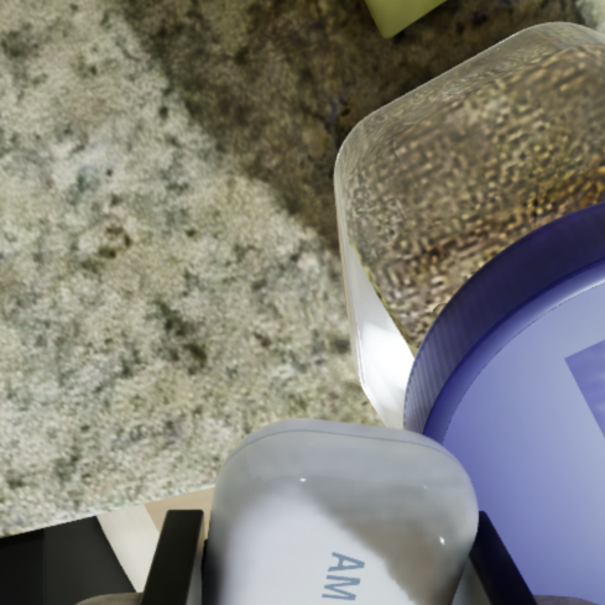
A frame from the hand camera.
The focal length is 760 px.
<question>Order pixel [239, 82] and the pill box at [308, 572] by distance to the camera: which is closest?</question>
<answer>The pill box at [308, 572].</answer>
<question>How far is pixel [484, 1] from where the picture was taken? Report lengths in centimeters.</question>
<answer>29.0 cm.</answer>
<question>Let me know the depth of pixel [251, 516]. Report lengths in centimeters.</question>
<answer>11.8 cm.</answer>
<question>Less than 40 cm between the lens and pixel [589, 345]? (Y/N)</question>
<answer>Y.</answer>
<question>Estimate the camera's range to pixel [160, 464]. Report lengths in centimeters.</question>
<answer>39.3 cm.</answer>
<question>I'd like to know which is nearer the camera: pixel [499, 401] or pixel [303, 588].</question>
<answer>Pixel [303, 588].</answer>
